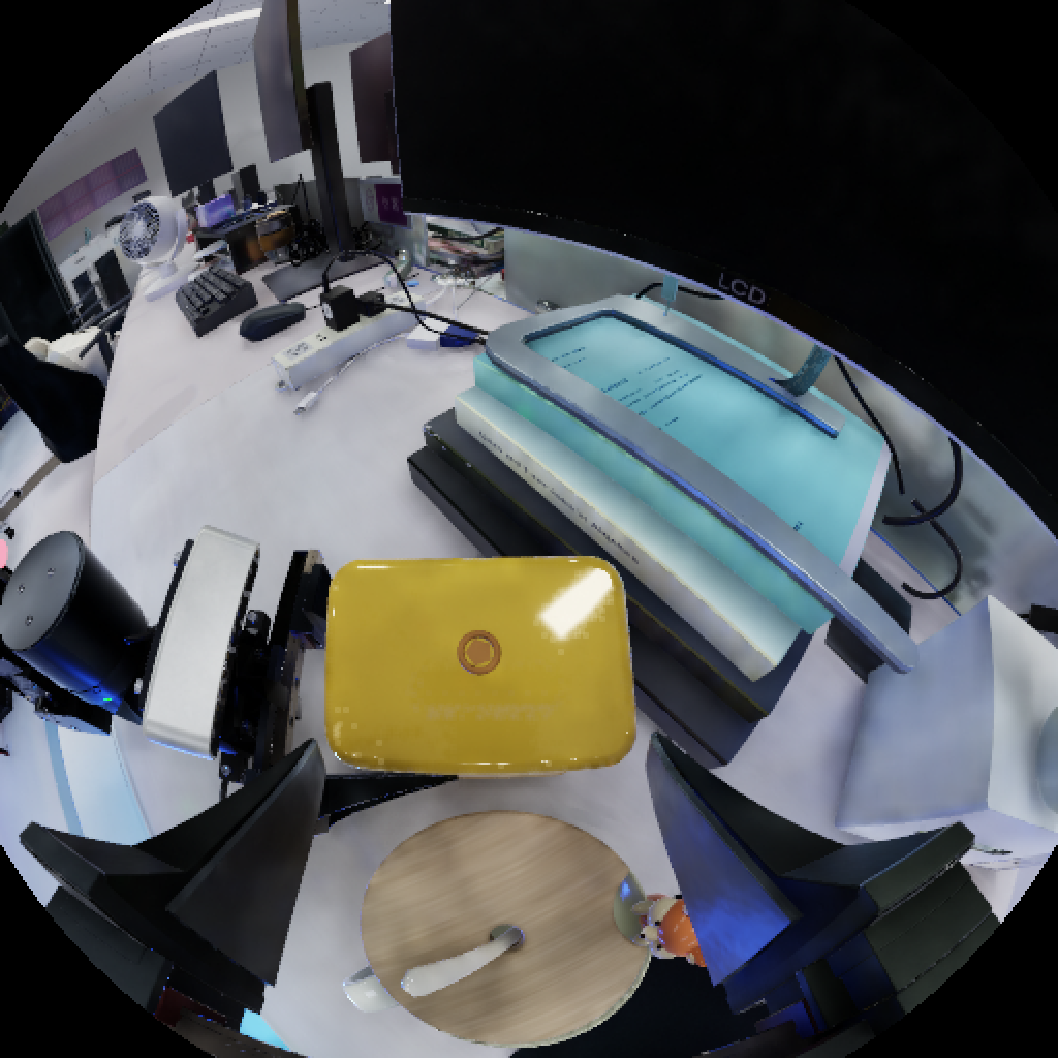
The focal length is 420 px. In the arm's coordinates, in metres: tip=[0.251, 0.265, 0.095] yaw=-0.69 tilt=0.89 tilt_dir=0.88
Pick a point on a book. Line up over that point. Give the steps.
Book: pixel (540, 465)
Spot straight below the gripper: (485, 763)
Gap right in the image ≈ 0.027 m
Gap up in the image ≈ 0.154 m
Image right, in the arm's axes = (cos(yaw), sin(yaw)) = (cos(-0.69), sin(-0.69)) = (0.771, -0.637)
Image up, in the arm's axes = (-sin(yaw), cos(yaw)) = (0.637, 0.771)
Move = gap right × image right + gap up × image up = 0.027 × (0.771, -0.637) + 0.154 × (0.637, 0.771) = (0.119, 0.102) m
New position = tip + move = (0.251, 0.265) + (0.119, 0.102) = (0.370, 0.367) m
Length of the move = √(0.119² + 0.102²) = 0.157 m
Already lined up (within 0.02 m)? 0.157 ≥ 0.02, so no
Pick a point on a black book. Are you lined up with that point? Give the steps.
Black book: pixel (496, 474)
Spot straight below the gripper: (485, 763)
Gap right in the image ≈ 0.002 m
Gap up in the image ≈ 0.170 m
Image right, in the arm's axes = (cos(yaw), sin(yaw)) = (cos(-0.69), sin(-0.69)) = (0.771, -0.637)
Image up, in the arm's axes = (-sin(yaw), cos(yaw)) = (0.637, 0.771)
Move = gap right × image right + gap up × image up = 0.002 × (0.771, -0.637) + 0.170 × (0.637, 0.771) = (0.110, 0.130) m
New position = tip + move = (0.251, 0.265) + (0.110, 0.130) = (0.361, 0.395) m
Length of the move = √(0.110² + 0.130²) = 0.170 m
Lined up (within 0.02 m)? 0.170 ≥ 0.02, so no
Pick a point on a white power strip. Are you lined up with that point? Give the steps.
White power strip: pixel (288, 362)
Spot straight below the gripper: (485, 763)
Gap right in the image ≈ -0.222 m
Gap up in the image ≈ 0.364 m
Image right, in the arm's axes = (cos(yaw), sin(yaw)) = (cos(-0.69), sin(-0.69)) = (0.771, -0.637)
Image up, in the arm's axes = (-sin(yaw), cos(yaw)) = (0.637, 0.771)
Move = gap right × image right + gap up × image up = -0.222 × (0.771, -0.637) + 0.364 × (0.637, 0.771) = (0.061, 0.422) m
New position = tip + move = (0.251, 0.265) + (0.061, 0.422) = (0.312, 0.687) m
Length of the move = √(0.061² + 0.422²) = 0.426 m
Lined up (within 0.02 m)? 0.426 ≥ 0.02, so no
